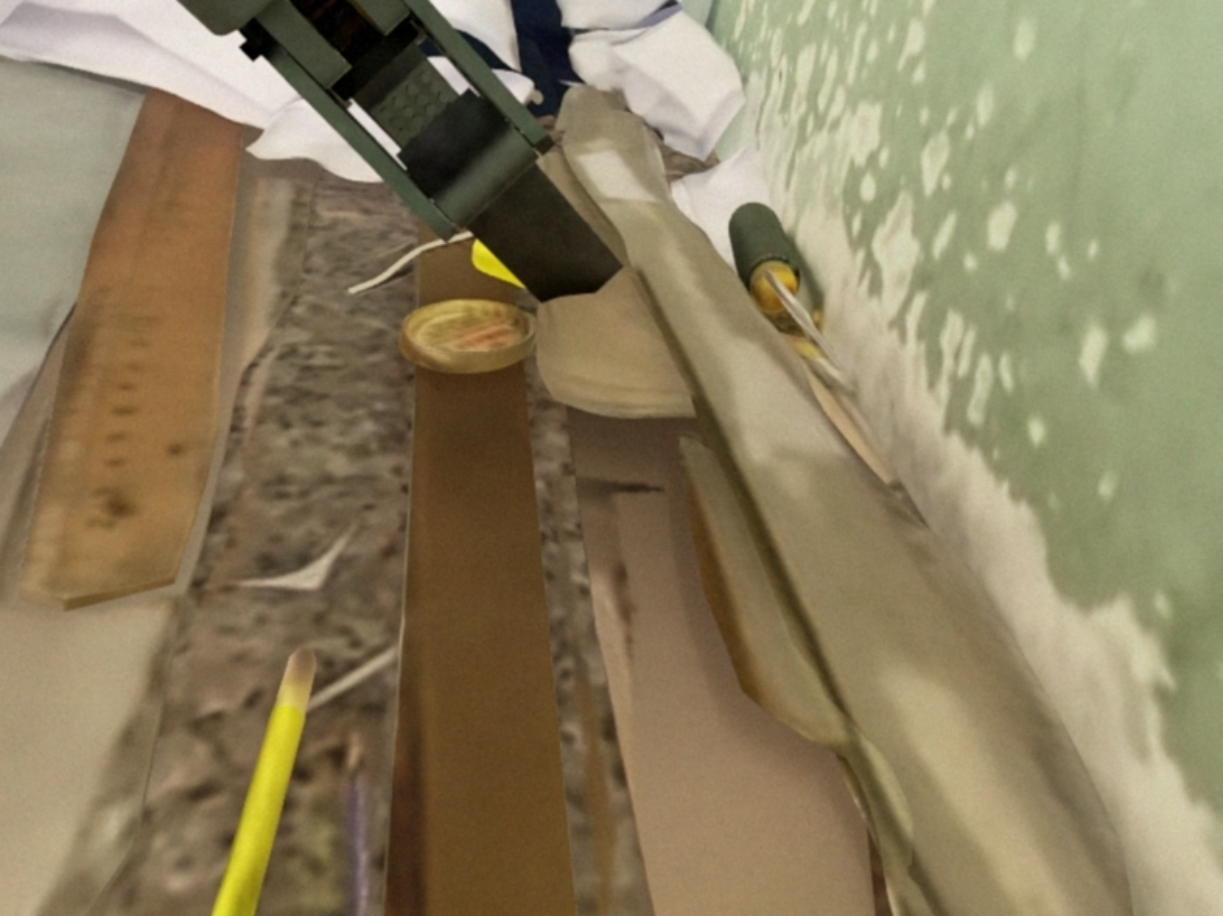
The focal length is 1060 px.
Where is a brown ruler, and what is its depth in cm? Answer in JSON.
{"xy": [481, 792], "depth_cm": 17.5}
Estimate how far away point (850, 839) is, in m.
0.182
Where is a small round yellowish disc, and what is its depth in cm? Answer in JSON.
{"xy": [425, 341], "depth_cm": 28.9}
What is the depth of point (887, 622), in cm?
20.6
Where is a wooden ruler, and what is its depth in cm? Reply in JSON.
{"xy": [136, 492], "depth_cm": 22.5}
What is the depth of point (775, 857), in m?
0.176
